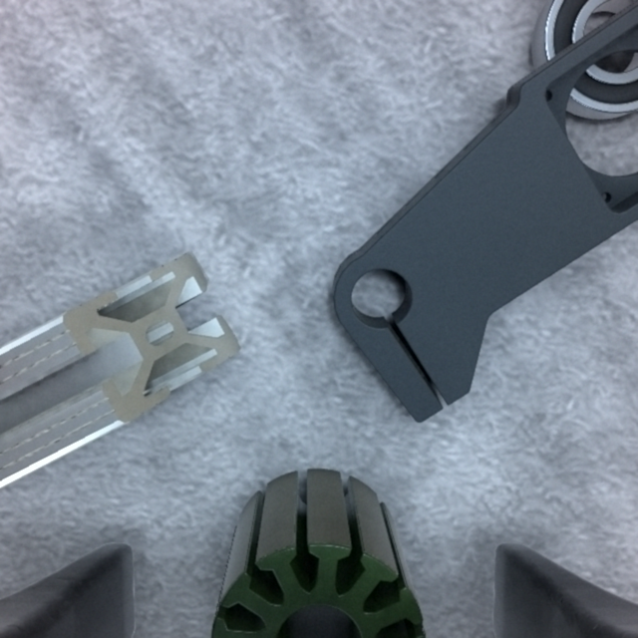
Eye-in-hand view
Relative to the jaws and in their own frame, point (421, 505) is 2.6 centimetres to the right, 1.0 centimetres up and 2.0 centimetres forward.
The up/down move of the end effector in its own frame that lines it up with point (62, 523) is 0.6 centimetres up.
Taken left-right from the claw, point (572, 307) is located 6.0 centimetres to the right.
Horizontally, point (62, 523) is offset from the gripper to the left.
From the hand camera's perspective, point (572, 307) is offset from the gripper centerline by 5.8 centimetres up.
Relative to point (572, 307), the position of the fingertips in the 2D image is lower.
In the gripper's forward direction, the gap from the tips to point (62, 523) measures 1.9 centimetres.
